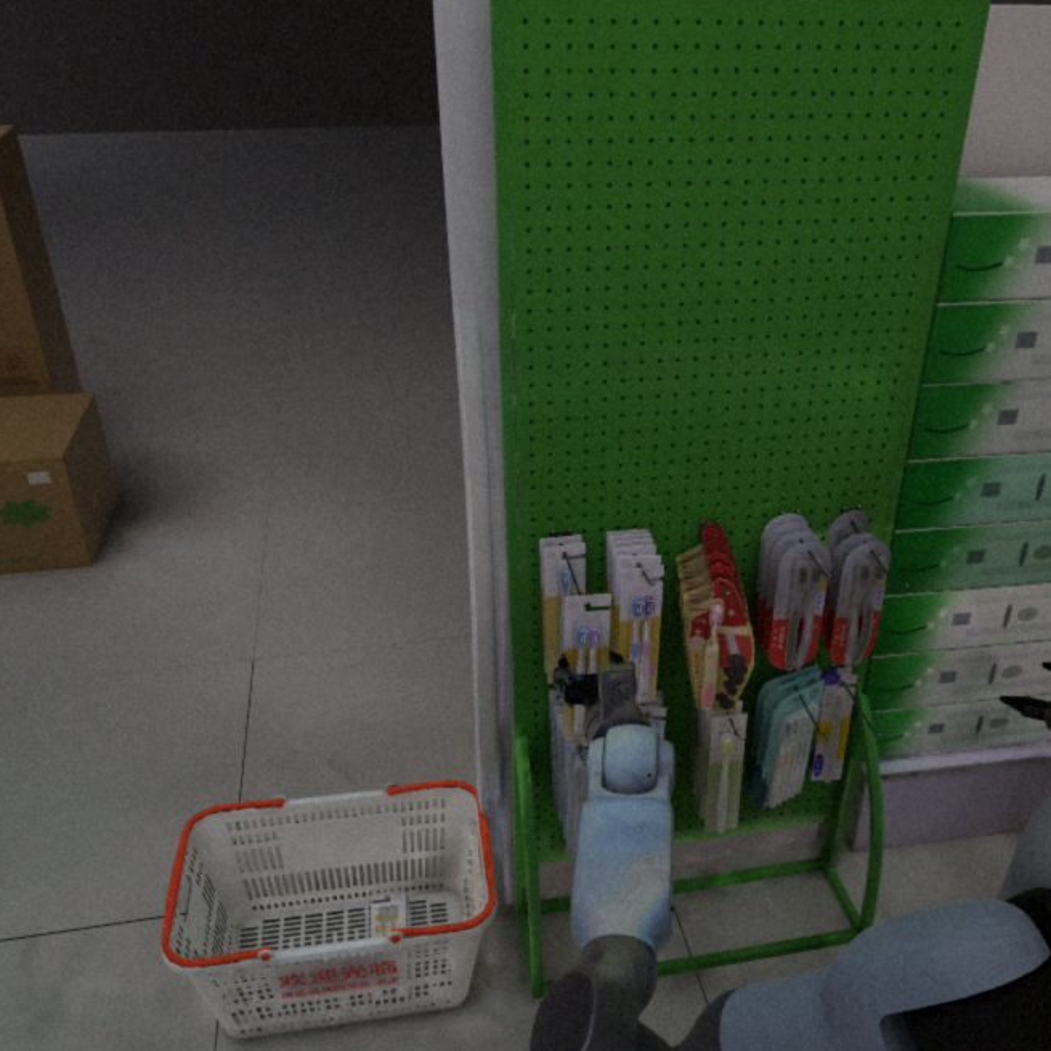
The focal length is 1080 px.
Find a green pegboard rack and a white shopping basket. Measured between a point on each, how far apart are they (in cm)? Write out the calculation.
Green pegboard rack: pixel (811, 190), depth ≈ 136.7 cm
White shopping basket: pixel (289, 966), depth ≈ 163.9 cm
Gap across the image ≈ 131.0 cm
Depth gap = 163.9 - 136.7 = 27.2 cm
Total distance = √(gap across the image² + depth gap²) = √(131.0² + 27.2²) = 133.8 cm
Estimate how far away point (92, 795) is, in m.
2.22
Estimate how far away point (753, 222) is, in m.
1.37
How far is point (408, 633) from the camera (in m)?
2.75
